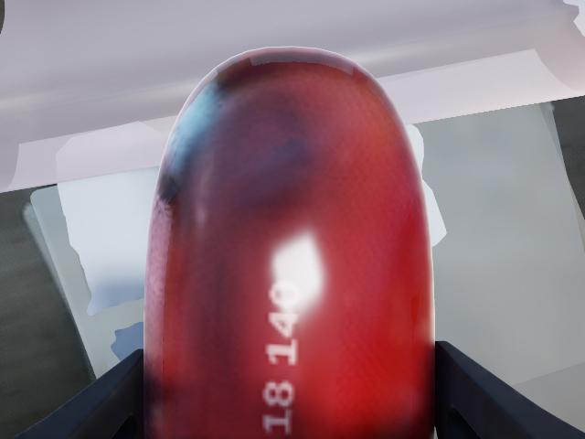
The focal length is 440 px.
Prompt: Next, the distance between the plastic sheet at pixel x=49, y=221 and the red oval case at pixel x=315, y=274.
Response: 0.139 metres.

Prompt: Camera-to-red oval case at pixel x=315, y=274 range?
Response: 0.090 metres.

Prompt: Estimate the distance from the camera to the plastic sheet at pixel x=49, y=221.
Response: 0.181 metres.

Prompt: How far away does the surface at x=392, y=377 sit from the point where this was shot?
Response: 0.094 metres.

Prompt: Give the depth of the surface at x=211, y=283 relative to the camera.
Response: 0.090 metres.

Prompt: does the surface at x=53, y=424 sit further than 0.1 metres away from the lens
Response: No.

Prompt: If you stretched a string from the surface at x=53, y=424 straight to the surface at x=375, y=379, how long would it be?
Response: 0.060 metres.

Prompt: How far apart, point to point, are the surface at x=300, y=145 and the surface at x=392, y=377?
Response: 0.052 metres.

